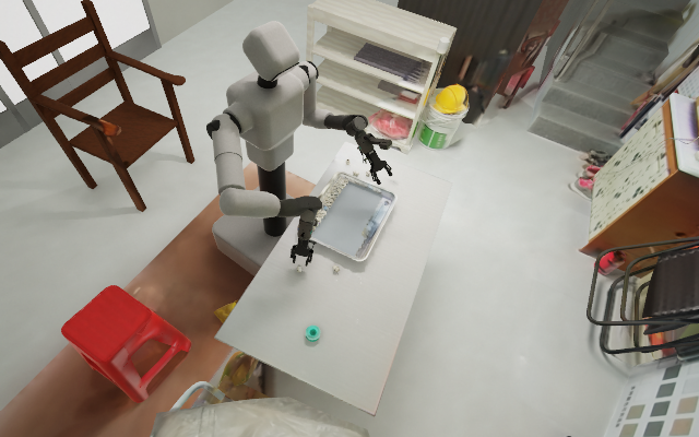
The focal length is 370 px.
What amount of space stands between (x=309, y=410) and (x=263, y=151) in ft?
3.323

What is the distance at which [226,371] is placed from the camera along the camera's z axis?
175.1cm

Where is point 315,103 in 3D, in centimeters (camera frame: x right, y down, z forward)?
(-15.7, -52.7, 168.7)

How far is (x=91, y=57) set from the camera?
6.789 ft

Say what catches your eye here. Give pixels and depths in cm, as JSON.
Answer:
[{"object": "rectangular tray", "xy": [360, 199], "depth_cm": 183.3}, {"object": "white curved tube", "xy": [194, 388], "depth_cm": 143.5}, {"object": "wooden armchair", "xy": [133, 137], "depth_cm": 222.0}, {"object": "yellow helmet", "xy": [452, 97], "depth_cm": 274.2}]

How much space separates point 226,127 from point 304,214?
1.324 feet

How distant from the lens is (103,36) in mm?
2071

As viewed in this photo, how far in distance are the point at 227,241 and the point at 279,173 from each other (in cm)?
59.7

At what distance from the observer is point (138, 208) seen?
234.2 centimetres

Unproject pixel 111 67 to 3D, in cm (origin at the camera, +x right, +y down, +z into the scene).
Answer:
(-142.2, -90.5, 221.0)

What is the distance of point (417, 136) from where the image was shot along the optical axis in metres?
3.106

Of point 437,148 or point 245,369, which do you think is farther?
point 437,148

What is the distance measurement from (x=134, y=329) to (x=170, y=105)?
1.381 m

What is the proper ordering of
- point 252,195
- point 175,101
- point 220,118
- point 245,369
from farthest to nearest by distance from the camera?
1. point 175,101
2. point 245,369
3. point 220,118
4. point 252,195

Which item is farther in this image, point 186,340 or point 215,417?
point 186,340

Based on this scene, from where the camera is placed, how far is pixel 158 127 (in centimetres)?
229.4

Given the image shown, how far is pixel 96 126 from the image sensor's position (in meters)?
1.800

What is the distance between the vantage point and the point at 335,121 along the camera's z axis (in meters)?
1.635
